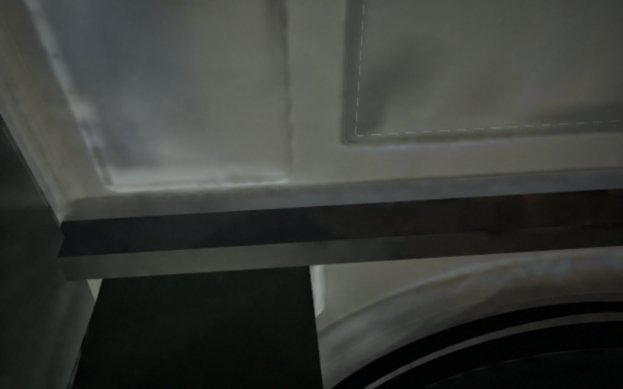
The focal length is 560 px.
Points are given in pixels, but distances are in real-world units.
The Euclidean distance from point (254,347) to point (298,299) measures 4.0 cm.
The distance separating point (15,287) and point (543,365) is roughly 31.5 cm.
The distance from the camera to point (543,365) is 36.6 cm.
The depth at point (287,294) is 32.1 cm.
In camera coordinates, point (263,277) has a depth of 33.1 cm.
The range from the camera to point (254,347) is 29.2 cm.
